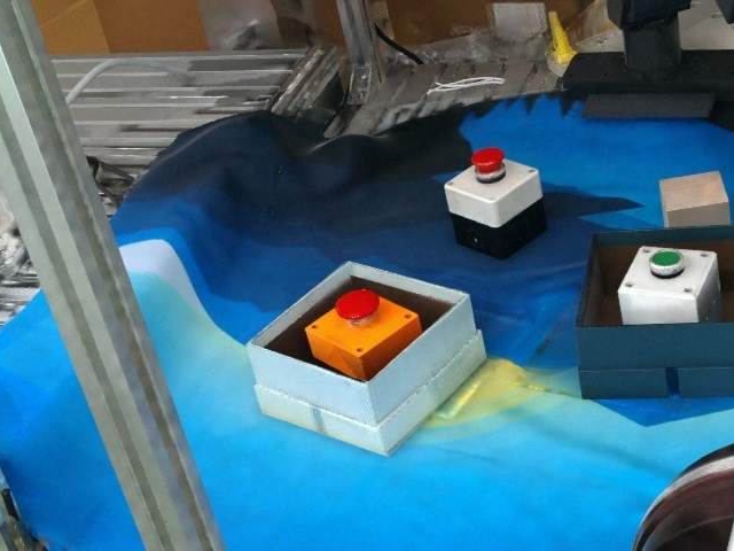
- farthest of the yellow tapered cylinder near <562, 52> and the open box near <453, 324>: yellow tapered cylinder
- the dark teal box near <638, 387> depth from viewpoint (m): 1.39
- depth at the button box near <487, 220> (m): 1.60
